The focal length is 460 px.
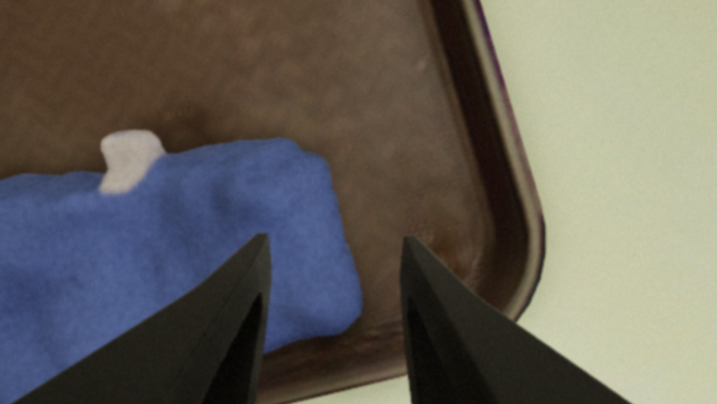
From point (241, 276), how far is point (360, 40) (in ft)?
0.569

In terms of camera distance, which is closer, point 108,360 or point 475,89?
point 108,360

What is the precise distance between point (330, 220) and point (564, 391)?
0.165 metres

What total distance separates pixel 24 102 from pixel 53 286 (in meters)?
0.098

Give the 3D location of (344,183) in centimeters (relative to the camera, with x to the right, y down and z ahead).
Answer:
(-0.7, -0.9, 22.8)

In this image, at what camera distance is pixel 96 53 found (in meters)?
0.227

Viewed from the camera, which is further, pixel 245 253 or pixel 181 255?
pixel 181 255

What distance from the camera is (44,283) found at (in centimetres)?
20.7

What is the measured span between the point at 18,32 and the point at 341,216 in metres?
0.196

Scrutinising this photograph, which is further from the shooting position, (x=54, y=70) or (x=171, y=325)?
(x=54, y=70)

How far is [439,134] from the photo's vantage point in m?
0.229

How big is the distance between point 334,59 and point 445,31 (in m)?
0.055

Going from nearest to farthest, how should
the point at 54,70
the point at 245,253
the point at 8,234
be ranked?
1. the point at 245,253
2. the point at 8,234
3. the point at 54,70

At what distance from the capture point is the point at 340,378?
8.08 inches

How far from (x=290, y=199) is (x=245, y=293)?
11.0 centimetres

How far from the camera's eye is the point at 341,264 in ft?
0.712

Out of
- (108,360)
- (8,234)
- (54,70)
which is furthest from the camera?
(54,70)

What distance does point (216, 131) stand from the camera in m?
0.227

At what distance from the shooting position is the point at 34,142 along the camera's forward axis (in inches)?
8.88

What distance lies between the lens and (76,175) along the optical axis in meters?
0.218

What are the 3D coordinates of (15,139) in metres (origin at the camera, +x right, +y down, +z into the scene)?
(-0.179, -0.033, 0.225)

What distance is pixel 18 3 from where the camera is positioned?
0.746 feet

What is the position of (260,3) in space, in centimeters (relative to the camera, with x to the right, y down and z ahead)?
(-5.0, -10.1, 22.9)
